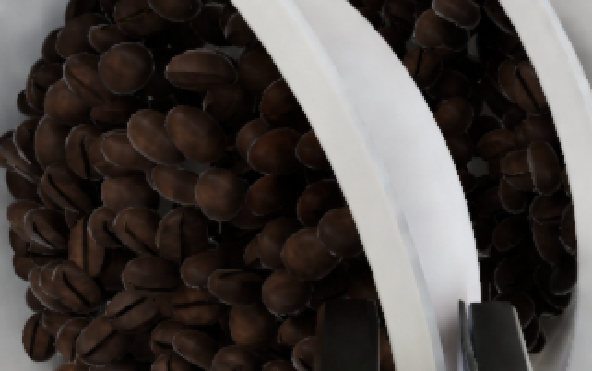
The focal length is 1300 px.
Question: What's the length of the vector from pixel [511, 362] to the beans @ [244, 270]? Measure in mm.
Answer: My estimate is 66 mm.

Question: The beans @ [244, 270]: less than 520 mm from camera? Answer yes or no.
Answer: Yes

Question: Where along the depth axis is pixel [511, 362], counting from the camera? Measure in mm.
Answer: That's 152 mm.

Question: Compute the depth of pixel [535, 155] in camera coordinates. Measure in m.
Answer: Depth: 0.226 m.

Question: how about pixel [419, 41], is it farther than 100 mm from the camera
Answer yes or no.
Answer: Yes

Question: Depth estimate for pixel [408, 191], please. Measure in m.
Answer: Depth: 0.161 m.

